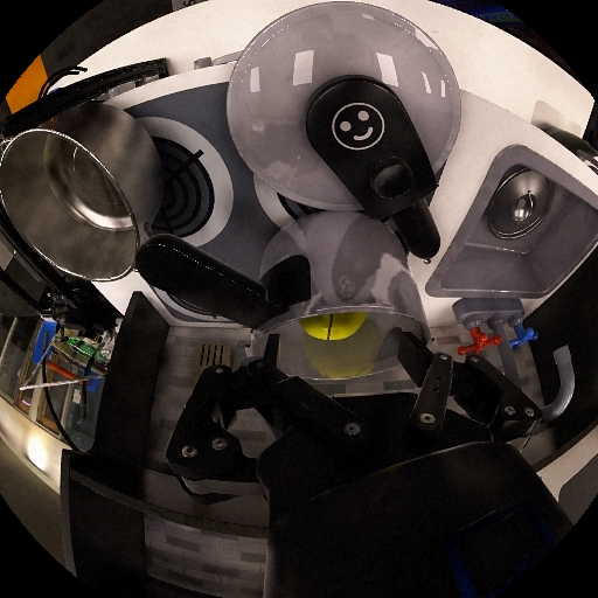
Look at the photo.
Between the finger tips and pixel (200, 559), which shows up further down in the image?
In the image, pixel (200, 559) appears further down.
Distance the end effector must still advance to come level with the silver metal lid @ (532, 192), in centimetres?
Still 5.2 centimetres.
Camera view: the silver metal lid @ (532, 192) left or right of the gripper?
right
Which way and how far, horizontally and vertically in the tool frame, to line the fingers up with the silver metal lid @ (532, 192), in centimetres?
Move the gripper 24.8 centimetres to the right and 14.6 centimetres up.
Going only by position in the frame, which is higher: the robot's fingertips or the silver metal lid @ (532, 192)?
The silver metal lid @ (532, 192) is higher in the frame.
